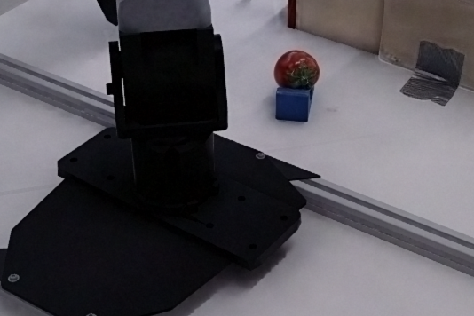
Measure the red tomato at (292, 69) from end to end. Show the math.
True size ≈ 4.1 cm
Endpoints: (274, 68), (319, 71)
Size in pixels = √((319 − 274)² + (71 − 68)²) = 45 px
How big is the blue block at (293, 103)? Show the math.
True size ≈ 3.3 cm
Endpoints: (276, 103), (311, 104)
Size in pixels = √((311 − 276)² + (104 − 103)²) = 35 px
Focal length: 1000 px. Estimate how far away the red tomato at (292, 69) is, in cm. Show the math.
Depth = focal length × true size ÷ size in pixels = 1000 × 4.1 ÷ 45 = 91.1 cm
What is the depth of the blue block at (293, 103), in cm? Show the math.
Depth = focal length × true size ÷ size in pixels = 1000 × 3.3 ÷ 35 = 94.3 cm
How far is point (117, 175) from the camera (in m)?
0.801
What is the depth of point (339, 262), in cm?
76.9
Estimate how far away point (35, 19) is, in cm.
106.6
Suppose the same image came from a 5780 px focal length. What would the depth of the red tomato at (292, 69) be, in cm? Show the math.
Depth = focal length × true size ÷ size in pixels = 5780 × 4.1 ÷ 45 = 526.6 cm
